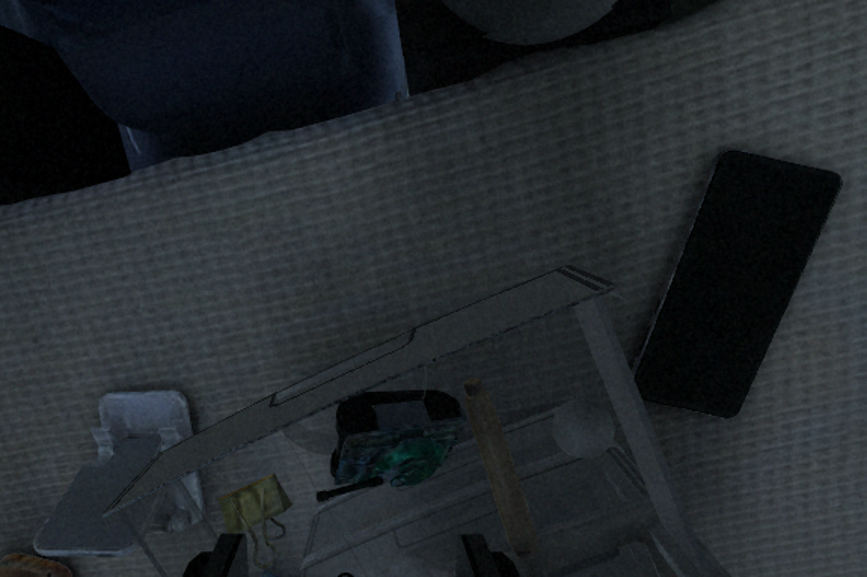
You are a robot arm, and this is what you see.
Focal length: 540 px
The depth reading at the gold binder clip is 256mm.
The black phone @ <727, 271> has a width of 78mm.
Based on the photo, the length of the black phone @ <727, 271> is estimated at 162mm.
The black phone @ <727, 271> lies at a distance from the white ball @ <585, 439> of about 203mm.
